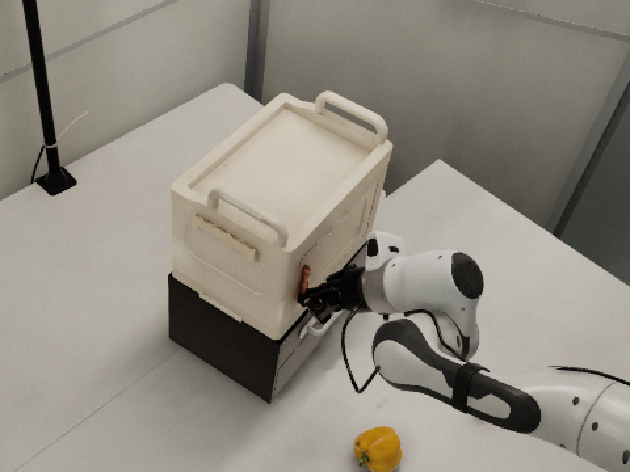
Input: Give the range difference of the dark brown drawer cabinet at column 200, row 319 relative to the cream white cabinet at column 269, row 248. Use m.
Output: 0.27 metres
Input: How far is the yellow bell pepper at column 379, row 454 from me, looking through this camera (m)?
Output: 1.54 metres
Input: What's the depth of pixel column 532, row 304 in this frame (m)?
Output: 1.91 metres
